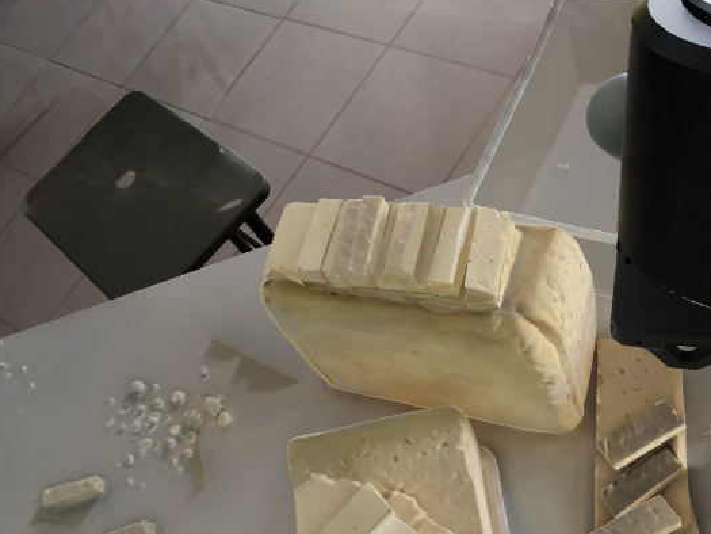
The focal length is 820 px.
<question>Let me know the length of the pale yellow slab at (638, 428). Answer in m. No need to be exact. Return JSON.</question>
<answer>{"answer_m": 0.05}</answer>
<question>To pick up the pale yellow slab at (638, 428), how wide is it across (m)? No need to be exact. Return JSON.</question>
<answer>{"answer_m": 0.02}</answer>
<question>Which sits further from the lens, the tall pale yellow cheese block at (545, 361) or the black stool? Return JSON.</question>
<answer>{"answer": "black stool"}</answer>
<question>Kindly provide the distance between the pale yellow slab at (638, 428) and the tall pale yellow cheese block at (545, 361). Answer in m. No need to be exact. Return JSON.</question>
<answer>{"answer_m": 0.10}</answer>
